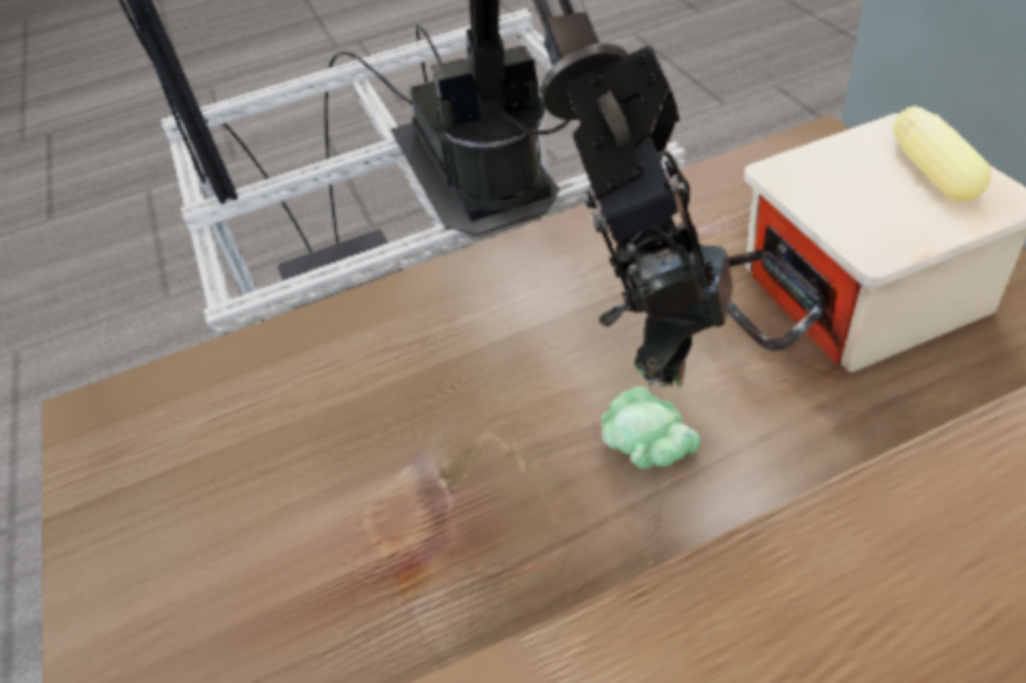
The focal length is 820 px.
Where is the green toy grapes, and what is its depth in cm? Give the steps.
Pixel: (661, 427)
Edges: (615, 399), (675, 460)
Size in pixels = √((675 - 615)² + (460 - 399)²) = 86 px
Actual size ≈ 6.0 cm
Distance = focal length · actual size / size in pixels = 820 · 6.0 / 86 = 57.2 cm
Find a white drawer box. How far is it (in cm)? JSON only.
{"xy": [823, 249], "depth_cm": 57.6}
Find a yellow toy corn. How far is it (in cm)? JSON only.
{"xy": [947, 146], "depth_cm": 57.9}
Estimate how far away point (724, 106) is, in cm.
221.3
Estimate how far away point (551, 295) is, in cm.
71.6
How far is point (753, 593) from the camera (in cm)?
37.5
